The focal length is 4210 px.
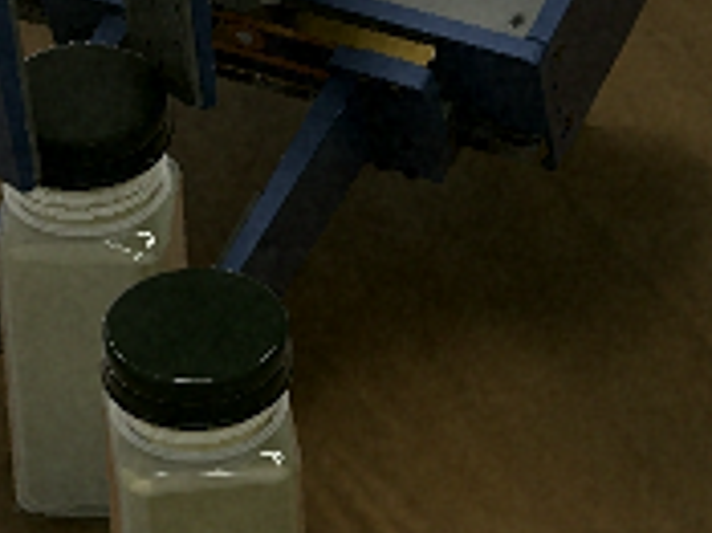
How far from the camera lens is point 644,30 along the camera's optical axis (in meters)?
1.159

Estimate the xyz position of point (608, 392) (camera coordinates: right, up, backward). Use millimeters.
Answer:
(62, -31, -1040)

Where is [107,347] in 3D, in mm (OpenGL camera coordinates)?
(-52, -17, -887)

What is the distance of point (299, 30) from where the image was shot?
101.4cm

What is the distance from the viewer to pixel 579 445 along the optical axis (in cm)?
102.4

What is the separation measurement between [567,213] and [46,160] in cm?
20.0

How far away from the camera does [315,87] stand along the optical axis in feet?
3.395

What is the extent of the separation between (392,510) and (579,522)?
0.147 ft

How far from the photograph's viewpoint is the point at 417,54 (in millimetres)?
1005

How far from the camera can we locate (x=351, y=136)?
39.92 inches

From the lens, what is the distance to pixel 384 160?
1.028m

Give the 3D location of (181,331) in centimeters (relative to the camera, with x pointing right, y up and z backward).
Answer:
(-3.7, -1.4, -89.0)

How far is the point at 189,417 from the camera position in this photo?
2.894 feet

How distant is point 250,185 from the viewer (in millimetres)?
1107
